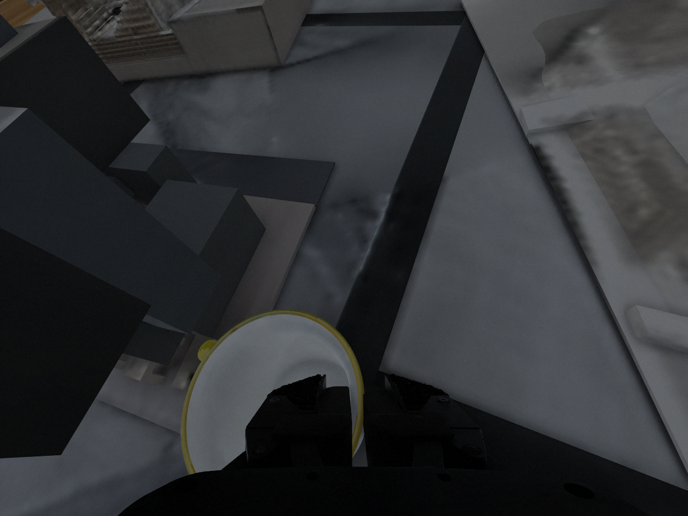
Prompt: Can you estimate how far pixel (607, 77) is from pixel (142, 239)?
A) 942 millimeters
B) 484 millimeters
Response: B

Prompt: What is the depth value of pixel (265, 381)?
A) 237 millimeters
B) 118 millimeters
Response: A

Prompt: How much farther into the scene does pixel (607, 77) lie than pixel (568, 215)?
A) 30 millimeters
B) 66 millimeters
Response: B

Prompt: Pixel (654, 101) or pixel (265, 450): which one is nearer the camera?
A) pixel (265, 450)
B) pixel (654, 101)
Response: A

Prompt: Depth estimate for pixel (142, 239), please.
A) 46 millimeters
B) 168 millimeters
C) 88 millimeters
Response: B

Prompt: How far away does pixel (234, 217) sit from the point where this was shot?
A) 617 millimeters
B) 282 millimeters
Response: B

